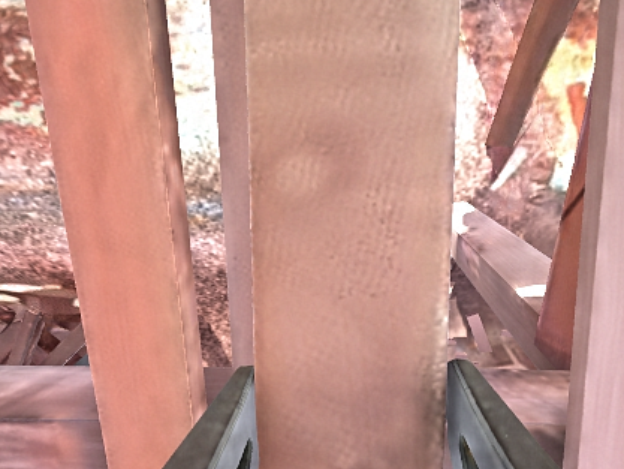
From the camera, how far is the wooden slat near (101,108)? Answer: 13.1 cm from the camera.
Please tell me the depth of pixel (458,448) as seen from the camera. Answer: Its depth is about 8.5 cm.
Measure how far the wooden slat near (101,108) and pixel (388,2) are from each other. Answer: Just about 10.5 cm.
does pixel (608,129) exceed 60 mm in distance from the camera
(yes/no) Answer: Yes
